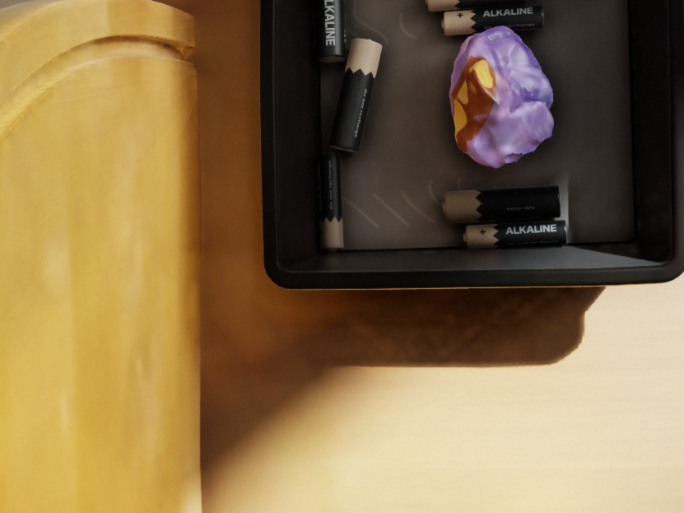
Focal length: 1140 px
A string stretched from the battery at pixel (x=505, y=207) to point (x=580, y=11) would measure 9 centimeters.
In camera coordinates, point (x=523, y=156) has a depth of 51 centimeters.
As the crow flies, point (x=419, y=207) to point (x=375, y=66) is 7 centimeters.
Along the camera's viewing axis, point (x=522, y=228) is 50 centimeters out.
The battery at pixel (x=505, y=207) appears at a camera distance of 49 centimeters.
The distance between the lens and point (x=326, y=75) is 52 centimeters.
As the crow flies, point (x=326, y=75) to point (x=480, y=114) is 8 centimeters.
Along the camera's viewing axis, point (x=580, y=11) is 50 centimeters out.
